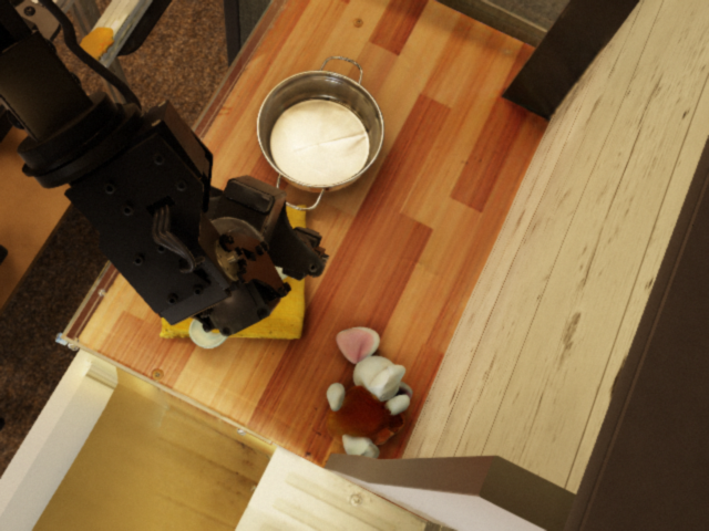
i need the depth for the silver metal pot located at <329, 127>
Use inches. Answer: 22.9
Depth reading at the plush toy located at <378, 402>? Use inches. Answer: 19.6
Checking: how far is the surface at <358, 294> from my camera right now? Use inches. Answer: 21.5
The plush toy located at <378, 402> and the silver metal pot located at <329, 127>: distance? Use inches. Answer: 8.8
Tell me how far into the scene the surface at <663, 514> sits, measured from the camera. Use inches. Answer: 6.6
